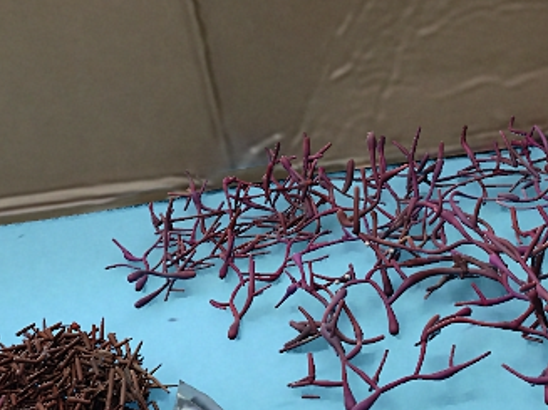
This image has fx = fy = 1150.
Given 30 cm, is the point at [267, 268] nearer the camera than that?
No.
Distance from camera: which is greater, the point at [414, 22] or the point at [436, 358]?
The point at [414, 22].
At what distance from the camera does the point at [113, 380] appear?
49.5 cm.
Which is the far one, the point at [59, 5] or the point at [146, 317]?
The point at [59, 5].
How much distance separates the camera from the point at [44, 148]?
79.0 cm.
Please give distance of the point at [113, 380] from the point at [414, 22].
32.8 cm.
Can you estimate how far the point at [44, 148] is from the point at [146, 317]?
22.8 cm.
